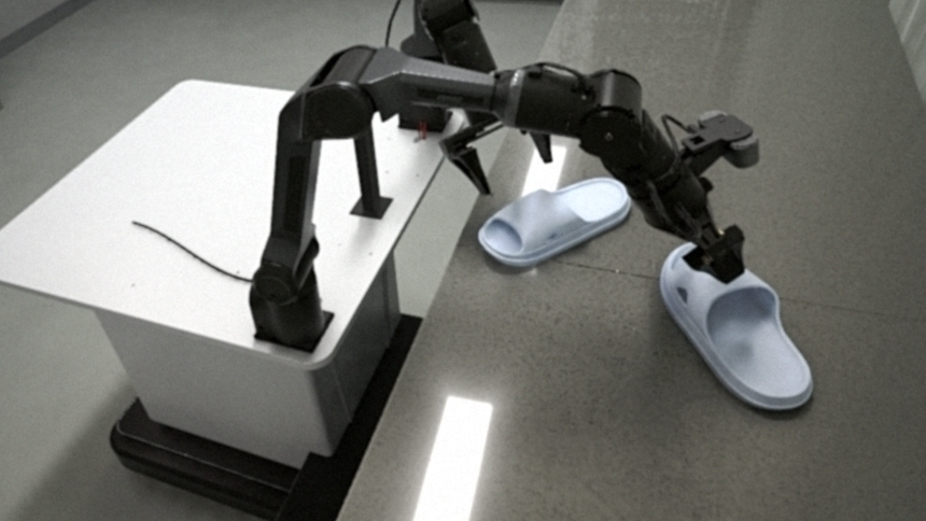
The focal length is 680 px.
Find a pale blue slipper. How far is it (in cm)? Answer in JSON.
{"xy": [755, 353], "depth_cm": 72.9}
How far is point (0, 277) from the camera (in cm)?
112.8
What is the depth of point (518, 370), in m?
0.761
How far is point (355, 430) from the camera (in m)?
1.424
